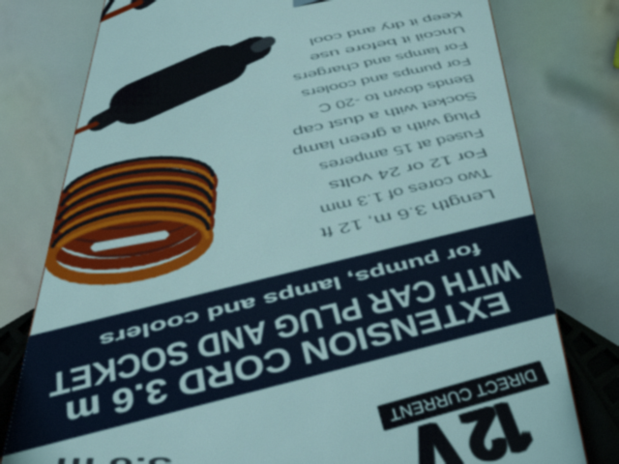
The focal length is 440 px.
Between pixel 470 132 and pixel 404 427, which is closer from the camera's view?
pixel 404 427

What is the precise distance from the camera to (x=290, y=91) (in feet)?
0.335

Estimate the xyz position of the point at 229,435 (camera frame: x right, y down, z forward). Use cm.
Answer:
(-1.4, 3.5, 7.6)

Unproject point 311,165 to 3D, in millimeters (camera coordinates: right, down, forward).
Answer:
(1, -14, 95)

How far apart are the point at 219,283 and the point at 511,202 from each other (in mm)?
62

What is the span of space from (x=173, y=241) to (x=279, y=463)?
0.046 meters

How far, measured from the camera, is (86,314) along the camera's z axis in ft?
0.275

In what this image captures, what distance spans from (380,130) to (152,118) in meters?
0.052

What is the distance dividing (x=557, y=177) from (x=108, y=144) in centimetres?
16.6

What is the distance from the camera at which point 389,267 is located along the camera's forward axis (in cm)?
8.6

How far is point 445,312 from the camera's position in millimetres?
83

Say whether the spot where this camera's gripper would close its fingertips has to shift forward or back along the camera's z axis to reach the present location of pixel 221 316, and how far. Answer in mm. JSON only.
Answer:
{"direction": "back", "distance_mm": 35}

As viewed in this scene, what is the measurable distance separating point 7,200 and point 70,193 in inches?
4.22

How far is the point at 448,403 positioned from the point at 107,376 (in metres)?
0.061

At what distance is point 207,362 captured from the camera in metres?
0.080

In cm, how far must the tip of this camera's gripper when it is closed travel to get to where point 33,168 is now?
12.9

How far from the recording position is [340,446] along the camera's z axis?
0.246 feet

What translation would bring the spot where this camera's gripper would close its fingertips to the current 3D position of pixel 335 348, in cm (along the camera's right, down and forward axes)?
(0.8, 0.7, -3.7)

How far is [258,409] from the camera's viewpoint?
0.253 feet

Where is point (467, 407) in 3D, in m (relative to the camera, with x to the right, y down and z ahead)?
(0.028, 0.031, 0.077)

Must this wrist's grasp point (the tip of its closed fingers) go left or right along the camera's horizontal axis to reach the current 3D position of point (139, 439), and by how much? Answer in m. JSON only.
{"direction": "left", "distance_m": 0.026}

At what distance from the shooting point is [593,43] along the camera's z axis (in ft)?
0.593

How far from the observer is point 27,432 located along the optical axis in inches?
3.00

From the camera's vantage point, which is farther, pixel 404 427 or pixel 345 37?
pixel 345 37
